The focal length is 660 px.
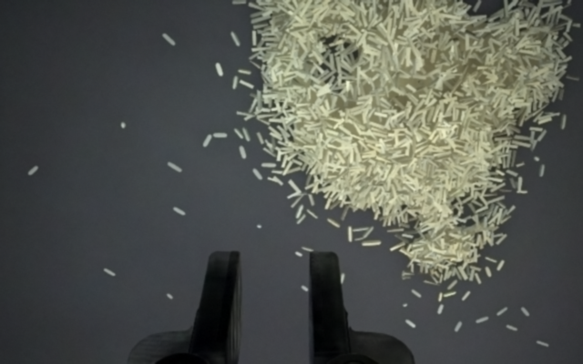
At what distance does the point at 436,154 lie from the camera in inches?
10.94

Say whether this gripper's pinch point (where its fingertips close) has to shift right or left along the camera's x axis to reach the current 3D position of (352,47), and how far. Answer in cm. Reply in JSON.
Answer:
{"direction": "right", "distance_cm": 2.9}

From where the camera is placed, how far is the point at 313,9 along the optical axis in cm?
25.7

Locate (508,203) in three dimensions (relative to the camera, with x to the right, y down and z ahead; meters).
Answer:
(0.100, 0.010, 0.303)

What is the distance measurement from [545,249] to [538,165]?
45mm

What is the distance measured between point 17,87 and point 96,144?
0.04m

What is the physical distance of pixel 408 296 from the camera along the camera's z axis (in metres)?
0.33

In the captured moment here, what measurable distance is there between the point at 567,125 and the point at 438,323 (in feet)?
0.38

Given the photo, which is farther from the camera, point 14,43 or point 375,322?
point 375,322

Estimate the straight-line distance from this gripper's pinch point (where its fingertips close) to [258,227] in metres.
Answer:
0.15

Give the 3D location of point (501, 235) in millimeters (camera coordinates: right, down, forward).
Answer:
(99, 25, 308)

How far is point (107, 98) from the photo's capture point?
0.28 m

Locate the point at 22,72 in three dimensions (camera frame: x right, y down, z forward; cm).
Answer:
(-11.4, -4.7, 27.8)

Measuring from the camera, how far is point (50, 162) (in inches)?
11.65

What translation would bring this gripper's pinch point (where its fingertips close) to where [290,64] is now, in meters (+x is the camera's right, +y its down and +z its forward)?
(0.003, -0.072, 0.115)

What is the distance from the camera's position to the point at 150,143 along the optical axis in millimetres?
292

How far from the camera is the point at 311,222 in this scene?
30.8cm

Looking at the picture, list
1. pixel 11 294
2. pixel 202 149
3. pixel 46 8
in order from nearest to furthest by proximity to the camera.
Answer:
1. pixel 46 8
2. pixel 202 149
3. pixel 11 294

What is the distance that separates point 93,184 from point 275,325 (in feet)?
0.38

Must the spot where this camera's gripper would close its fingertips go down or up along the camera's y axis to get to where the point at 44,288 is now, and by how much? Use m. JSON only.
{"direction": "down", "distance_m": 0.029}

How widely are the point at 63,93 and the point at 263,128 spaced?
0.287 feet

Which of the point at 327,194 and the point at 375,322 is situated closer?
the point at 327,194

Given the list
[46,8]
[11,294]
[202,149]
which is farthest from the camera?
[11,294]

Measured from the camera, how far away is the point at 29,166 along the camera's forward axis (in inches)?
11.69

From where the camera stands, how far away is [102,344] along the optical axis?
1.114 ft

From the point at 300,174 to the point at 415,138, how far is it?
2.19 inches

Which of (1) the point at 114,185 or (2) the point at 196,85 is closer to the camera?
(2) the point at 196,85
